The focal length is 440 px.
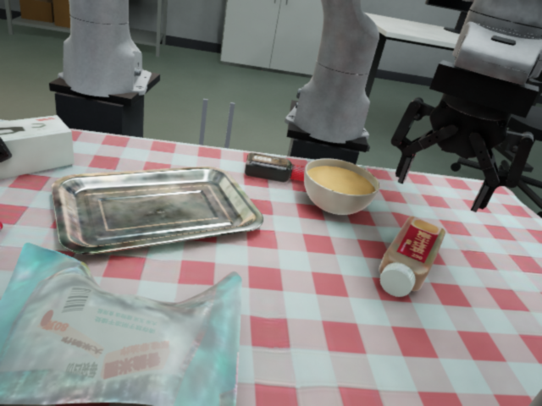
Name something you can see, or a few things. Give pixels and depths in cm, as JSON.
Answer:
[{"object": "light brown bottle", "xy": [425, 240], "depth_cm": 58.8}, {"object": "black bottle", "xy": [267, 165], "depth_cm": 71.8}, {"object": "silver metal tray", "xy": [125, 194], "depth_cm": 61.6}, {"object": "white cardboard box", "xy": [23, 137], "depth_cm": 59.5}]

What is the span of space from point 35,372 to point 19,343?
32 mm

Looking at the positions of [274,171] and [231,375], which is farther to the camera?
[274,171]

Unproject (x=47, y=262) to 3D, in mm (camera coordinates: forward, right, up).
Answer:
(424, -218, -58)

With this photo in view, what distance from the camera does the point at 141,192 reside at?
2.060ft

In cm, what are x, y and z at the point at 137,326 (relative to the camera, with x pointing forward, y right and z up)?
(37.3, -11.4, -10.6)

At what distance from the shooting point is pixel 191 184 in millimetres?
673

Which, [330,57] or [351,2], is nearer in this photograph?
[351,2]

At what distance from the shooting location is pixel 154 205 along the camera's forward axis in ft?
1.990

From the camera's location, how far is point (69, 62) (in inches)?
34.97

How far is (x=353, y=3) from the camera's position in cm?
77.4

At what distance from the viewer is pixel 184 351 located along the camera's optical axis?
36.7 cm

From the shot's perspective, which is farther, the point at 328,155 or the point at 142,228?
the point at 328,155

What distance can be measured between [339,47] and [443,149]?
39.5 cm

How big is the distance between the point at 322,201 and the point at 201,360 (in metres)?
0.336

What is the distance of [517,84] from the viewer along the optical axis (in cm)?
39.9

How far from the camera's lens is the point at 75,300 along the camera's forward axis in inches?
15.02

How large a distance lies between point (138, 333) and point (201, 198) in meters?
0.300
